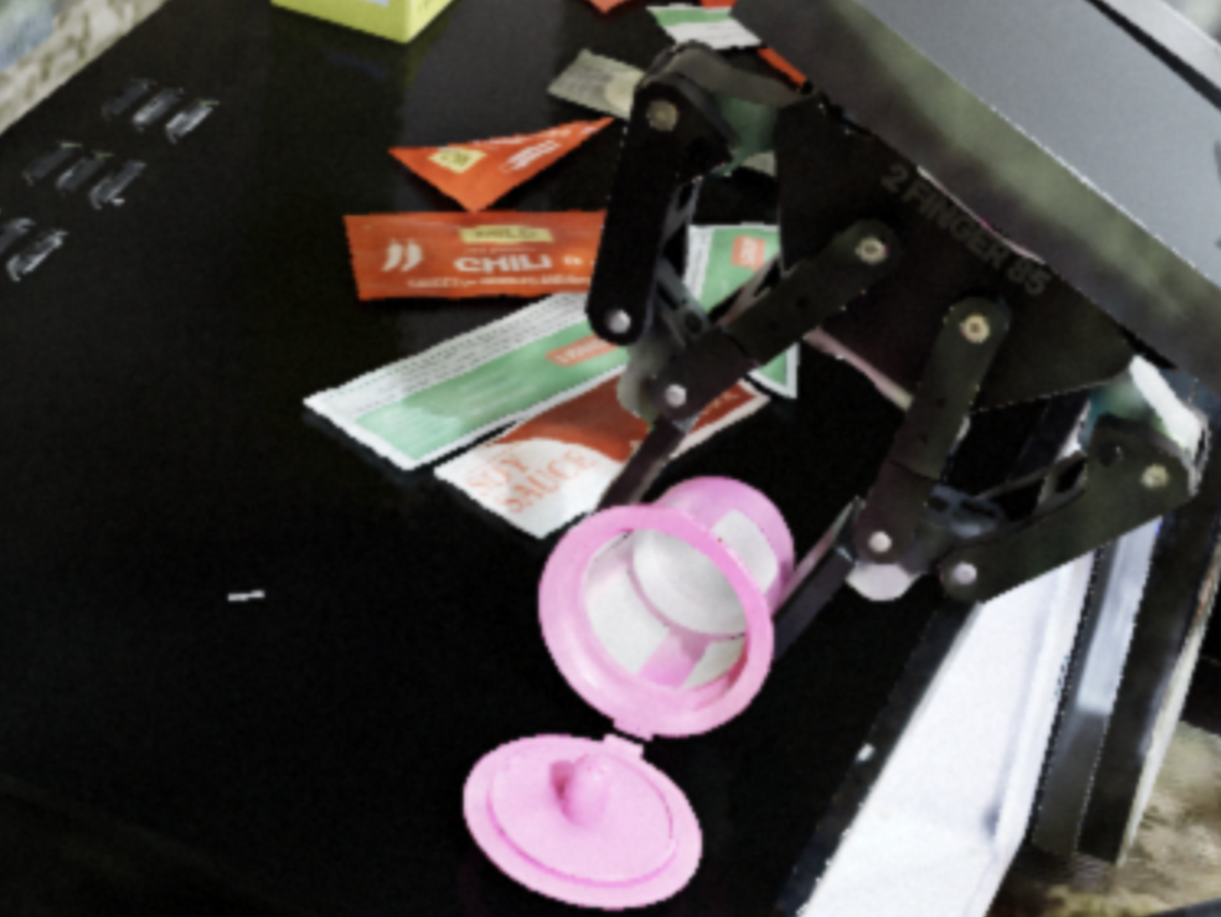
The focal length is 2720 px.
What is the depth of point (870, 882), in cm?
91.1
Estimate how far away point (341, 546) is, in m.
0.643
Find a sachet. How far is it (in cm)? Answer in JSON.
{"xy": [409, 403], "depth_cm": 68.4}
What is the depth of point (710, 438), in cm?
69.0
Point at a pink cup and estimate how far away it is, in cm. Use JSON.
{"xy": [651, 605], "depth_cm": 61.2}
